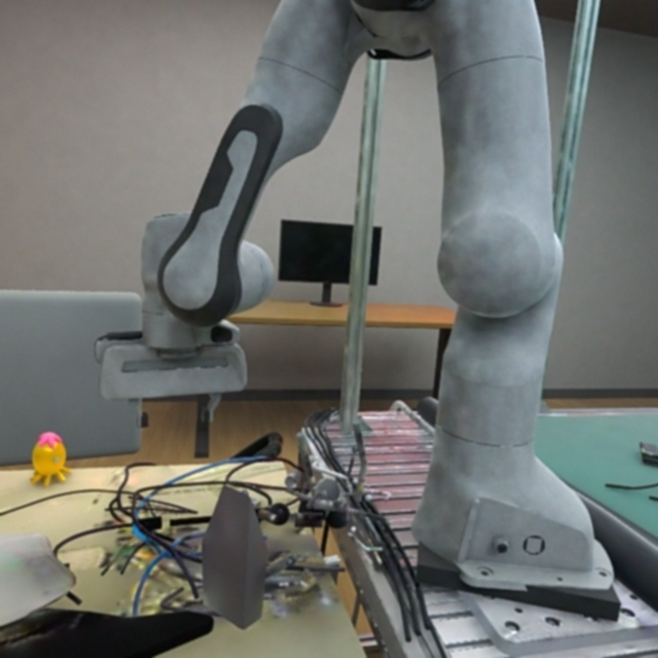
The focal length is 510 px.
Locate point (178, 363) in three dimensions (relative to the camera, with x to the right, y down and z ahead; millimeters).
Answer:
(-211, 48, 719)

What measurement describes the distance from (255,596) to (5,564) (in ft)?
0.887

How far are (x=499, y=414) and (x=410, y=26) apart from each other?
0.423 m

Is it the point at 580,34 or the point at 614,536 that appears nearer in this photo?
the point at 614,536

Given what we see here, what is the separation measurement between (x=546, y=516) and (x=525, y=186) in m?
0.342

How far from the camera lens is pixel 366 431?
1.039 metres

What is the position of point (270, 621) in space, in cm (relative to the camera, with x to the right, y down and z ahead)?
(-6.2, 31.3, 55.1)

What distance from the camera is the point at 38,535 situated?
0.612m

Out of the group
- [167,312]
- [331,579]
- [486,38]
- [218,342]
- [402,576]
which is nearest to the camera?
[486,38]

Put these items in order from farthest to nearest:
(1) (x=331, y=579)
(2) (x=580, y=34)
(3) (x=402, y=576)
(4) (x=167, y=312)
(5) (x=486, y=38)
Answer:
1. (2) (x=580, y=34)
2. (4) (x=167, y=312)
3. (1) (x=331, y=579)
4. (3) (x=402, y=576)
5. (5) (x=486, y=38)

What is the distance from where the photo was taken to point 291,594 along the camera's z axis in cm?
59.4

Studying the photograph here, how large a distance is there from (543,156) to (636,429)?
901 mm

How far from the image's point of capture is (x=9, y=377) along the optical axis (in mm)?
1258

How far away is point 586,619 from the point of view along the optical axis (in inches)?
20.59

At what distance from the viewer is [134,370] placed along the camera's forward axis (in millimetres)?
698

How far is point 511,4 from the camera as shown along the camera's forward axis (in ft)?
1.630

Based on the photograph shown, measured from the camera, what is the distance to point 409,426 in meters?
1.085

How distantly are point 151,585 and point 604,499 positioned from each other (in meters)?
0.677

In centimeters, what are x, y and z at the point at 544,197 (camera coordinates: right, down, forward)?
(20.6, -12.5, 49.1)

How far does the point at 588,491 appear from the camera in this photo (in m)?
0.836

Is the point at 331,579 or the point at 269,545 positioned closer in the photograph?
the point at 331,579

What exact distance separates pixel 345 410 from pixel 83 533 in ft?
1.693
